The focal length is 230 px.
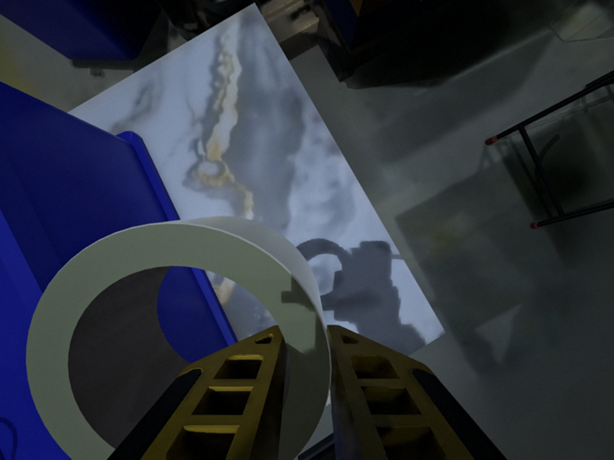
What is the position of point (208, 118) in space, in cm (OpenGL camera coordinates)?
(-15.7, 17.9, -36.7)

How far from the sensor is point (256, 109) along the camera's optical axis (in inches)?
14.48

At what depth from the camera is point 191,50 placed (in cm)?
36.6

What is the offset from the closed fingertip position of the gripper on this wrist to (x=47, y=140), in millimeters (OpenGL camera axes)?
(-248, 128, -124)

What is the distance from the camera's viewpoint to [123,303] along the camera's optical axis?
9.8 centimetres

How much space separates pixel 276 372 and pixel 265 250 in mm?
37

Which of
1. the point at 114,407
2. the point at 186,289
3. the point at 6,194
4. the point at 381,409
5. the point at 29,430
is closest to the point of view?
the point at 381,409

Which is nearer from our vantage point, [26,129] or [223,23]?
[26,129]

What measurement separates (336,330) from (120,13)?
1.518 m

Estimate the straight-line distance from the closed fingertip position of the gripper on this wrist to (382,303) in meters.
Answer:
0.314

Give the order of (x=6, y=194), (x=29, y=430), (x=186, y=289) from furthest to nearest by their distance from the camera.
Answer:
(x=29, y=430)
(x=186, y=289)
(x=6, y=194)

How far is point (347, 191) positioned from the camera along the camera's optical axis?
37.1 centimetres

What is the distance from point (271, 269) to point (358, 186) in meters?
0.322

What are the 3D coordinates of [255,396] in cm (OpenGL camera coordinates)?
(-1.2, -3.9, -5.4)

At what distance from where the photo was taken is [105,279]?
75 mm

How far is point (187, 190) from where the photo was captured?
366 mm

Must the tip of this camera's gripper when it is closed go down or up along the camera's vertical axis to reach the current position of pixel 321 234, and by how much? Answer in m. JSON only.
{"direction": "up", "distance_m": 0.036}

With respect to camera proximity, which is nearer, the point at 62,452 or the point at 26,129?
the point at 26,129

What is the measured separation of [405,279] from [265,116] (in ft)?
1.139

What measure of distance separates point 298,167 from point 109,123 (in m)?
0.307

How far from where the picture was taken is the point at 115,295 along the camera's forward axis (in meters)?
0.089

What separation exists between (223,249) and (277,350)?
0.120 ft

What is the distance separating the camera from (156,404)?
5.2cm

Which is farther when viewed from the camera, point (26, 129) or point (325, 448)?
point (325, 448)

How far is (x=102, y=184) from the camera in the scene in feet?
0.853

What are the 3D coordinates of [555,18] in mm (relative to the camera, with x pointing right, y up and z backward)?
(1208, 1030, -1114)

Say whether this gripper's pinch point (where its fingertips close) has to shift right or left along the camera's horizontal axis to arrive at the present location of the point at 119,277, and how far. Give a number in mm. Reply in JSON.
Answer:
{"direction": "left", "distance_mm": 62}
